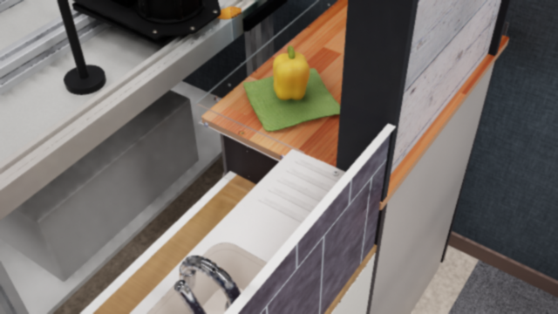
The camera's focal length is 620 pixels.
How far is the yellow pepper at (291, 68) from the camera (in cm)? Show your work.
True size ≈ 6.8 cm
Endpoints: (291, 46), (291, 98)
Size in pixels = 98 - 46 = 52 px
Distance from the camera = focal length · true size / size in pixels = 620 · 6.8 / 52 = 81.1 cm
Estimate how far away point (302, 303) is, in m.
0.604
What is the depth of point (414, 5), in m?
0.528
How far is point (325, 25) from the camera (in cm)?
95.9
